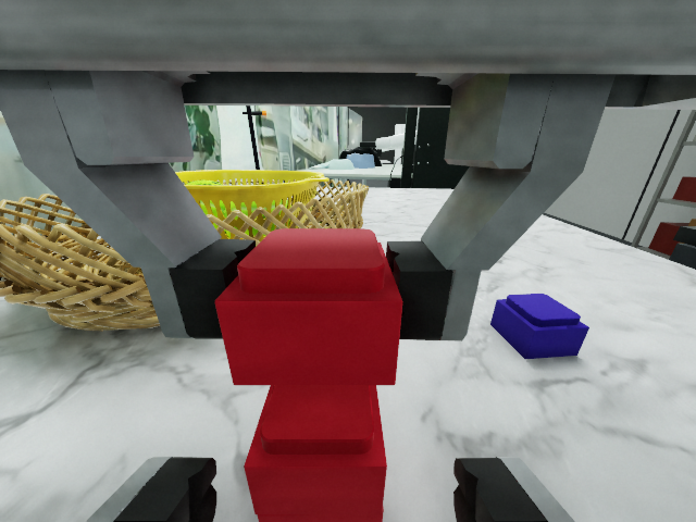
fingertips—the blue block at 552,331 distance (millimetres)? about 132 mm
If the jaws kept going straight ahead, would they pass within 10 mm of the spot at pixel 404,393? no
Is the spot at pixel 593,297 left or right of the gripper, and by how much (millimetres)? 197 mm right
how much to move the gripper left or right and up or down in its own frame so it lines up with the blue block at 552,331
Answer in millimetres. 110 mm right, 17 mm up
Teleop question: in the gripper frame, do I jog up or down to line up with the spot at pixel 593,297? up
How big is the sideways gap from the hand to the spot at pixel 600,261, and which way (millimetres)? 271 mm right
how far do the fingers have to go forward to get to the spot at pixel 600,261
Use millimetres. about 210 mm
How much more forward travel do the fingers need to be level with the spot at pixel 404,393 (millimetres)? about 55 mm
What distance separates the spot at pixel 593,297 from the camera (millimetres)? about 204 mm
